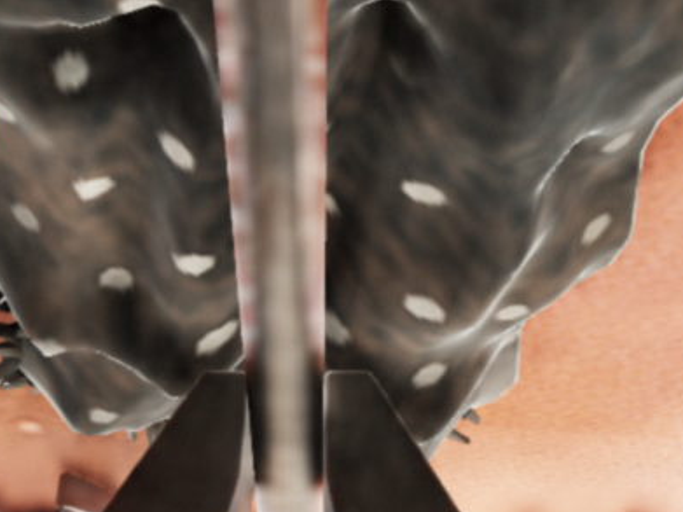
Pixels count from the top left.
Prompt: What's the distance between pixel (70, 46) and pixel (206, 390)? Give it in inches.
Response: 1.2 in.

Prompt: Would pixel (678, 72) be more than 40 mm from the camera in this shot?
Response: Yes.

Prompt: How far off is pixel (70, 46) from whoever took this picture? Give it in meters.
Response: 0.108 m.

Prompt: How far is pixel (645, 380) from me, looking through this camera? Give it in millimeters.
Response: 167 mm.

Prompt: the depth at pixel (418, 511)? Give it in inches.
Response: 3.5 in.

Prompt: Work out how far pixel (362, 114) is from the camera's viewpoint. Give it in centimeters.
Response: 11.7 cm.

